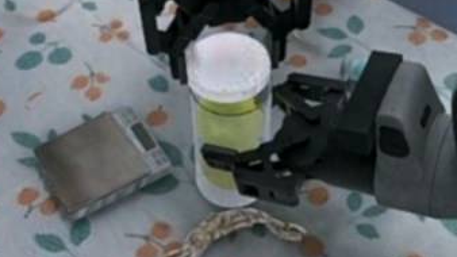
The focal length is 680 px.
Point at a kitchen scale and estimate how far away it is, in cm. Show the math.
Position in the image: (89, 175)
Endpoints: (51, 185), (151, 135)
Span in pixels = √((151 - 51)² + (185 - 135)²) = 112 px
True span ≈ 12.4 cm
Distance = focal length × true span / span in pixels = 680 × 12.4 / 112 = 75.3 cm
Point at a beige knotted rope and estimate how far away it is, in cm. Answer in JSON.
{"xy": [211, 230], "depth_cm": 69.3}
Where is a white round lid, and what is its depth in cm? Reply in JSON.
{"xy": [241, 65], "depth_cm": 59.5}
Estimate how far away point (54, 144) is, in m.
0.757
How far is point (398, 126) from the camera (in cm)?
50.6
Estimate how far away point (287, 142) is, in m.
0.603
